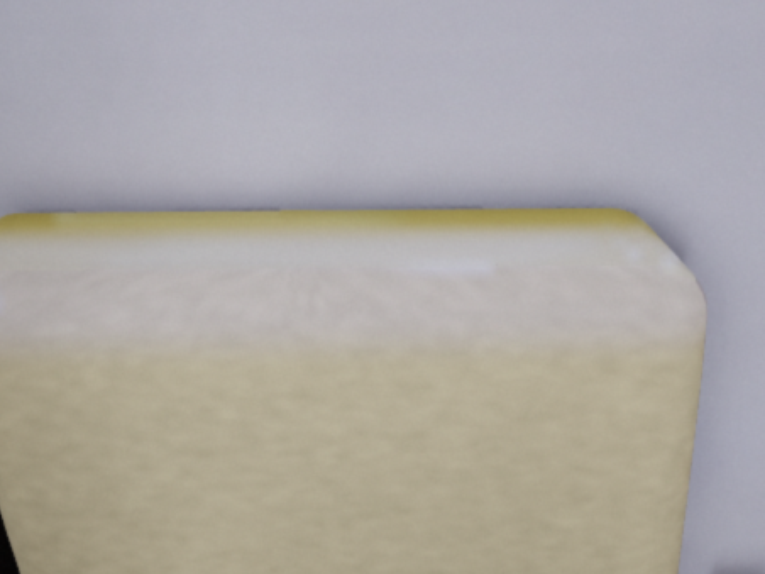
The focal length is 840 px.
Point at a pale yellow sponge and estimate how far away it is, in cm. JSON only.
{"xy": [202, 439], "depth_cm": 8.1}
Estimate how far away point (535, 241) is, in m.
0.082
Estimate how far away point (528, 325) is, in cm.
7.7
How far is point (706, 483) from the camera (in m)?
0.107
